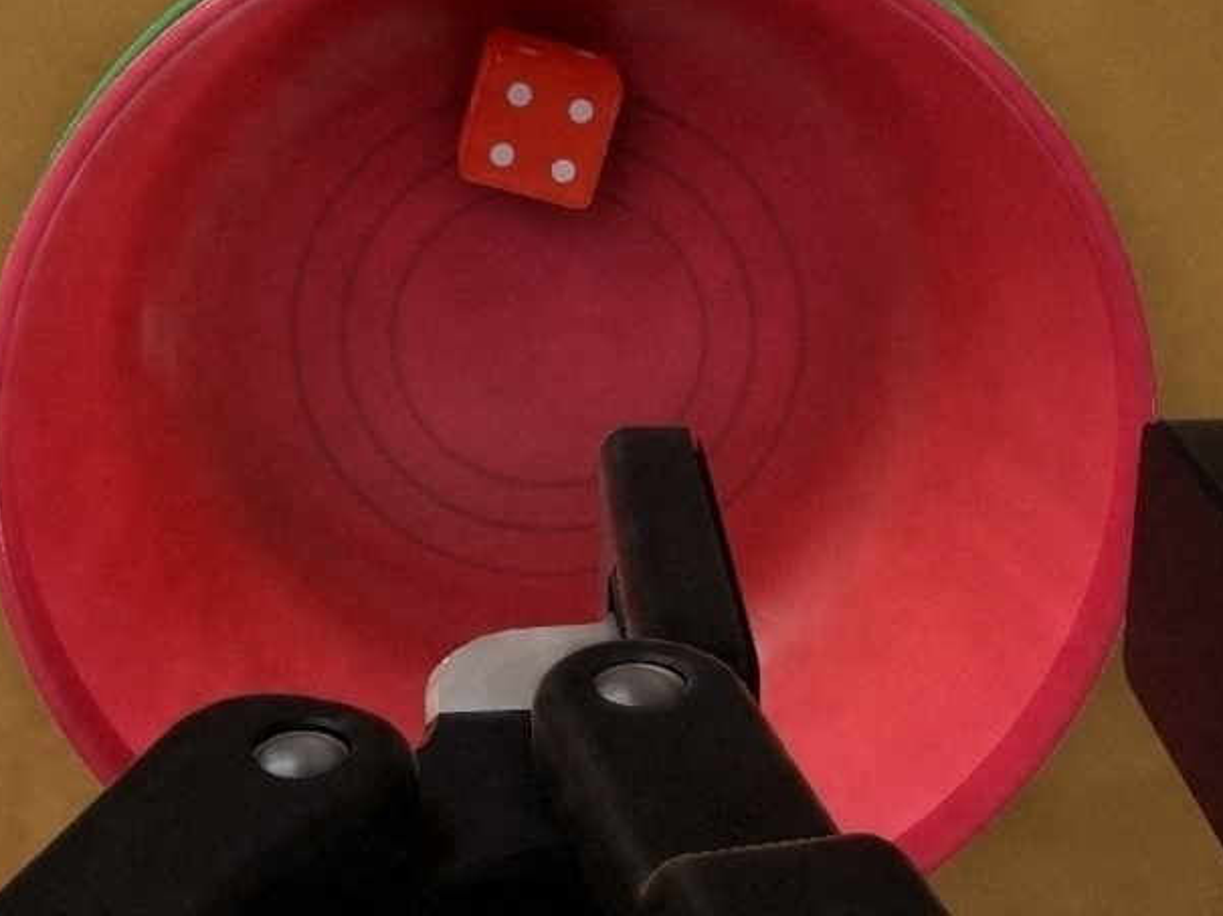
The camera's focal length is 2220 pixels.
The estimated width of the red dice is 17 millimeters.
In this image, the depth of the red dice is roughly 242 millimeters.
